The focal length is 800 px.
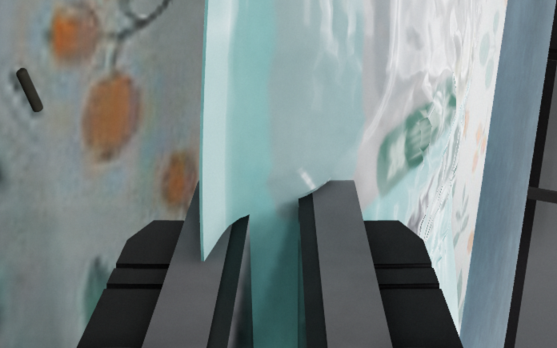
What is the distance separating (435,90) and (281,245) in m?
0.050

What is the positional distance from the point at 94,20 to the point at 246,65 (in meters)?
0.167

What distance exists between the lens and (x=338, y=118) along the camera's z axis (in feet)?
0.305

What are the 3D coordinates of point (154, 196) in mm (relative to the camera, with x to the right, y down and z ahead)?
(-43, 8, 276)

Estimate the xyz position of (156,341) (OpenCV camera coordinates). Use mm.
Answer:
(-10, 13, 63)

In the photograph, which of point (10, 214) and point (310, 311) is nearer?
point (310, 311)

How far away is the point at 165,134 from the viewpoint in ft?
0.905

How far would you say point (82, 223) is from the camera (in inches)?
9.63

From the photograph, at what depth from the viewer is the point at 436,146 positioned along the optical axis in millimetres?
133

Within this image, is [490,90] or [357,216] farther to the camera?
[490,90]

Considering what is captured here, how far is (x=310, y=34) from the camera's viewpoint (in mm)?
82

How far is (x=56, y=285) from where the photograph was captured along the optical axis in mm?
239

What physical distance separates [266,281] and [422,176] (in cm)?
4.8

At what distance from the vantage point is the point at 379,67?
99mm

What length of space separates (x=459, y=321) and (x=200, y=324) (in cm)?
75.6

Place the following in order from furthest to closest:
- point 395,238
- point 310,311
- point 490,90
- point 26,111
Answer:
point 490,90 → point 26,111 → point 395,238 → point 310,311

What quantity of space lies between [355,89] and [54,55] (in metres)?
0.147

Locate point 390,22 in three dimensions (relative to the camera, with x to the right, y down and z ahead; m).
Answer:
(0.014, -0.019, 0.100)

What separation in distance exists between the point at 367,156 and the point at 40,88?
140 mm

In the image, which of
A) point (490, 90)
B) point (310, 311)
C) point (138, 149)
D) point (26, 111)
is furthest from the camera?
point (490, 90)

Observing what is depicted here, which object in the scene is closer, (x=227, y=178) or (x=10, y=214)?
(x=227, y=178)

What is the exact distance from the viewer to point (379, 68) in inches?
3.90

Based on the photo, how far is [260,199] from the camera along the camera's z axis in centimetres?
8.4
